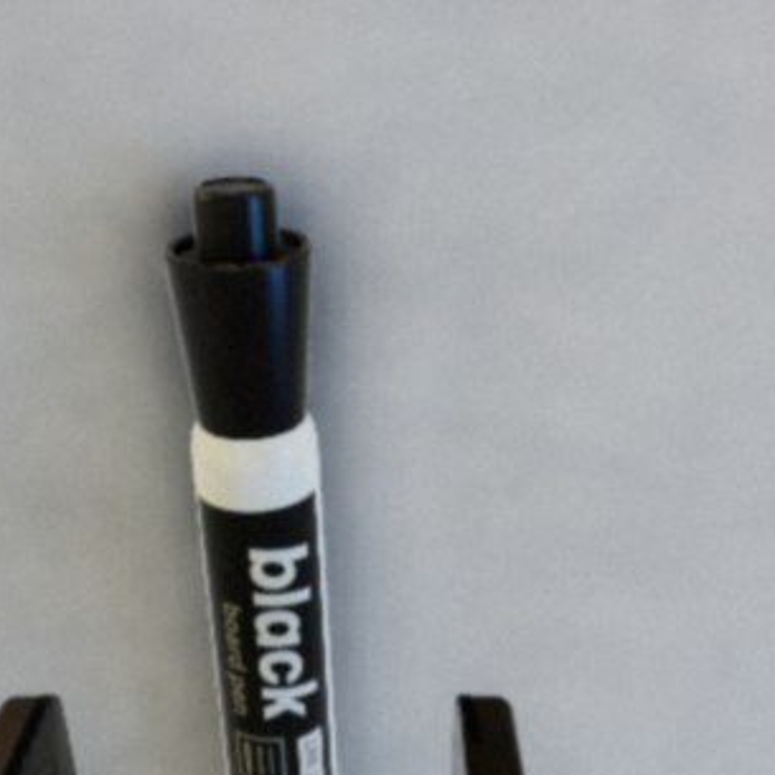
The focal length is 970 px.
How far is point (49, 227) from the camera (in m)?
0.128
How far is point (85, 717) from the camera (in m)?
0.169
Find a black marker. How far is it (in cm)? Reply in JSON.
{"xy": [240, 537], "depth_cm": 13.0}
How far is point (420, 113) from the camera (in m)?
0.121
